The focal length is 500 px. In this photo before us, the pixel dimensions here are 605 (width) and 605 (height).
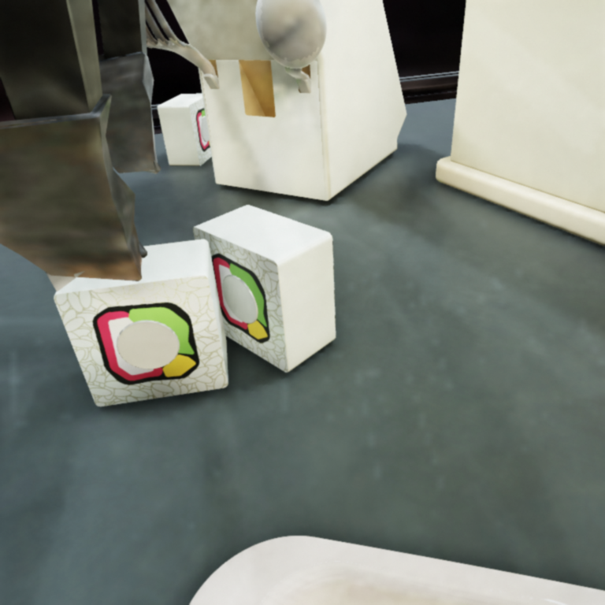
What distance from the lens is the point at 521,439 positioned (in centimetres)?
12.2

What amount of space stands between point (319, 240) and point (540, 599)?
9.2cm

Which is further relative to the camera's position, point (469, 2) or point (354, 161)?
point (354, 161)

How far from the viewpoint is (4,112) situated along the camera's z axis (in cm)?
39.4

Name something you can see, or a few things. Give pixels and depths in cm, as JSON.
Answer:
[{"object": "toy spoon", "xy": [295, 31], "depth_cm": 18.6}, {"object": "toy fork", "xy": [209, 76], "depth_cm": 24.5}, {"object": "small white block", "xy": [172, 351], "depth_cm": 13.3}]

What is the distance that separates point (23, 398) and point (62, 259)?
0.081 metres

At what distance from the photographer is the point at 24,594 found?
0.098 m

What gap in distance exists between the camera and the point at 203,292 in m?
0.125

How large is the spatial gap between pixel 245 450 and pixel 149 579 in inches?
1.39

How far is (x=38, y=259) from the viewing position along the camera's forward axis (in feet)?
0.275

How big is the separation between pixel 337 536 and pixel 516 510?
0.038m

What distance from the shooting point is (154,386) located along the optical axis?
13.9 centimetres

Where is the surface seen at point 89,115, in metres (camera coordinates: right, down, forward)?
(-0.029, -0.025, 0.067)

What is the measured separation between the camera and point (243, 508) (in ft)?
0.363

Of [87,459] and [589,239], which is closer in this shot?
[87,459]

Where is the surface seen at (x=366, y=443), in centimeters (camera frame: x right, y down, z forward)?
(1.6, 3.5, 12.4)

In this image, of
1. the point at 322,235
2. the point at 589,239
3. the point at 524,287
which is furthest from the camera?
the point at 589,239

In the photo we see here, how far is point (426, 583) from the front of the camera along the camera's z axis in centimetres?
8.2
